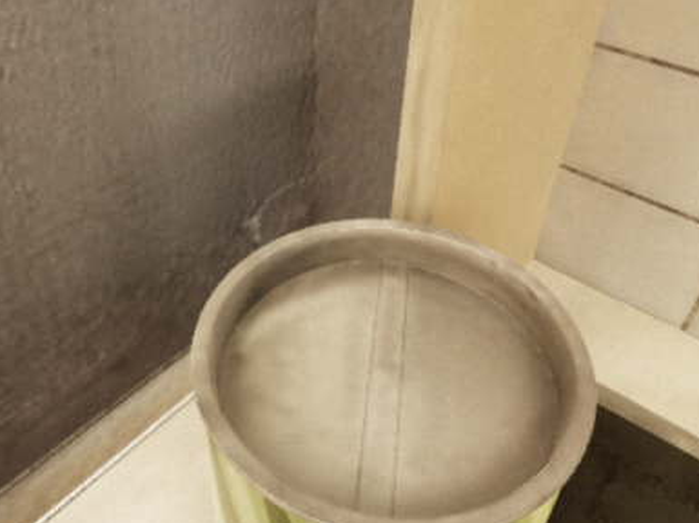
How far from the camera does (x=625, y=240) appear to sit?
20.2 cm

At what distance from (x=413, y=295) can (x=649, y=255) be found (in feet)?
0.309

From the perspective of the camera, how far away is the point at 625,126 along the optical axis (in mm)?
183

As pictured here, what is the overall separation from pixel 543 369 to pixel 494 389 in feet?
0.035

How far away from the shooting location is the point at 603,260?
8.25 inches

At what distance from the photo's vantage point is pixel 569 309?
0.687ft

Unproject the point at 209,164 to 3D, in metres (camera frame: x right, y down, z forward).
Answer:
(-0.076, -0.053, 0.368)

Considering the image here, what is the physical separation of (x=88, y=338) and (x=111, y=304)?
20mm

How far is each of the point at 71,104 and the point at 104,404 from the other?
0.173m

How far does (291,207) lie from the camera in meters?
0.447

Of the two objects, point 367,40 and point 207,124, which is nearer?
point 207,124

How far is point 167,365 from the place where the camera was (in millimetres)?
163

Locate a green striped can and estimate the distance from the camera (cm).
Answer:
[387,476], 10.8 cm

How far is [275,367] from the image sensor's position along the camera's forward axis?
123mm

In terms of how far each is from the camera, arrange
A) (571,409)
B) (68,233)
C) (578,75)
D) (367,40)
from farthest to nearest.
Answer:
(367,40), (68,233), (578,75), (571,409)

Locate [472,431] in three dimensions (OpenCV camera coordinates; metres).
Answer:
(0.020, 0.027, 0.116)

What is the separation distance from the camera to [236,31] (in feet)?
1.128

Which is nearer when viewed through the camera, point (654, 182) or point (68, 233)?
point (654, 182)
